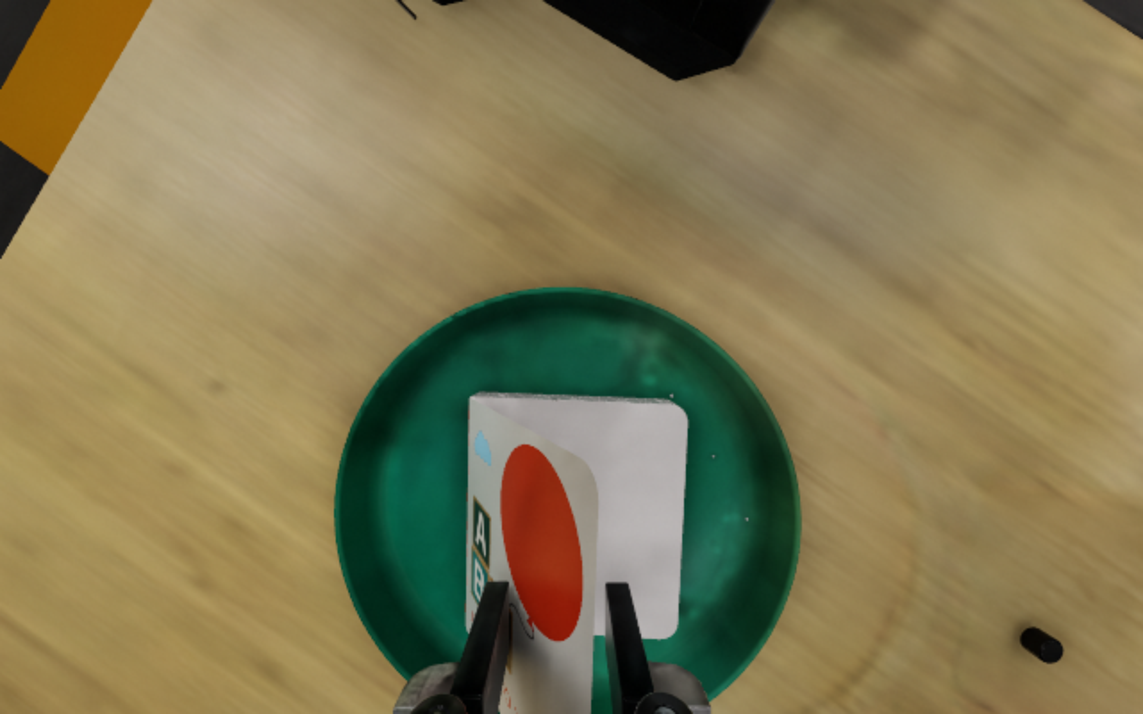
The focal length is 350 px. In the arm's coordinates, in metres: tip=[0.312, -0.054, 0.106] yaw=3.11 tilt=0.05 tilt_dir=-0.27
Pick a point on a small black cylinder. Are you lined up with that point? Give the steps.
Small black cylinder: at (1042, 647)
Going straight down, the gripper lands at: (565, 546)
Error right in the image ≈ 0.197 m
Error up in the image ≈ -0.041 m
Image right, in the arm's axes = (cos(yaw), sin(yaw)) = (cos(3.11), sin(3.11)) = (-1.000, 0.032)
Image up, in the arm's axes = (-sin(yaw), cos(yaw)) = (-0.032, -1.000)
Move = error right × image right + error up × image up = 0.197 × (-1.000, 0.032) + (-0.041) × (-0.032, -1.000) = (-0.196, 0.047) m
New position = tip + move = (0.312, -0.054) + (-0.196, 0.047) = (0.116, -0.007) m
Distance to move = √((-0.196)² + 0.047²) = 0.202 m
Lined up (within 0.02 m)? 0.202 ≥ 0.02, so no
